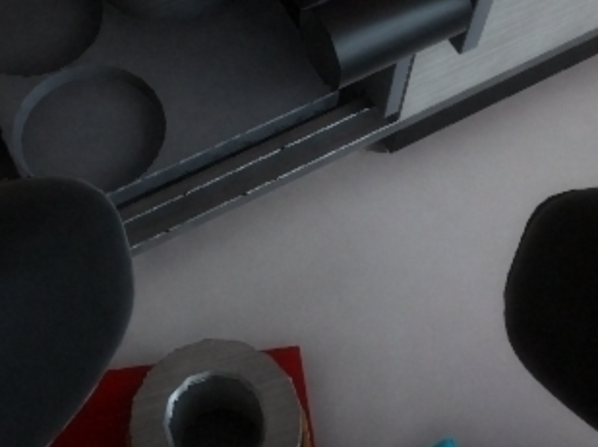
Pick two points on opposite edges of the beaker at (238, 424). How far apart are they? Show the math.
Real span ≈ 4.0 cm
Endpoints: (130, 424), (301, 424)
Span in the image = 301 − 130 = 171 px
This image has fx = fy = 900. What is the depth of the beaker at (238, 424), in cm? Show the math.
Depth = focal length × real span / span in the image = 900 × 4.0 / 171 = 21.1 cm
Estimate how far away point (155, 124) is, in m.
0.261
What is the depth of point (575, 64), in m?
0.304
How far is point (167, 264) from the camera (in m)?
0.274
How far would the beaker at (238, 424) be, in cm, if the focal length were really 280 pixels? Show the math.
Depth = focal length × real span / span in the image = 280 × 4.0 / 171 = 6.5 cm
